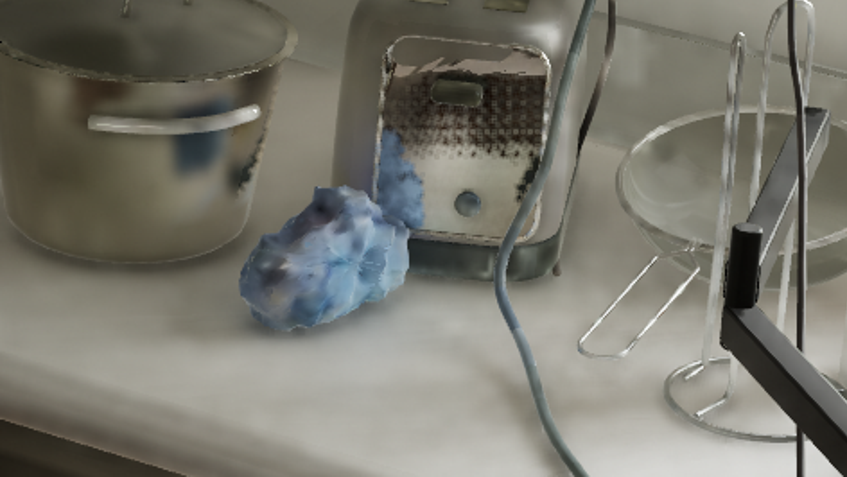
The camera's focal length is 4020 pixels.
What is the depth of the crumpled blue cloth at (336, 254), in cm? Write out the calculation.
Actual size ~ 11.0 cm
Opposite edges: (262, 324), (381, 213)
Size in pixels = sqrt((381 - 262)**2 + (324 - 213)**2) = 163 px
Depth = focal length * actual size / size in pixels = 4020 * 11.0 / 163 = 271.3 cm
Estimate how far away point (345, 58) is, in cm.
273.5
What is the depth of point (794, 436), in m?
2.549
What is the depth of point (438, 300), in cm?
271.3
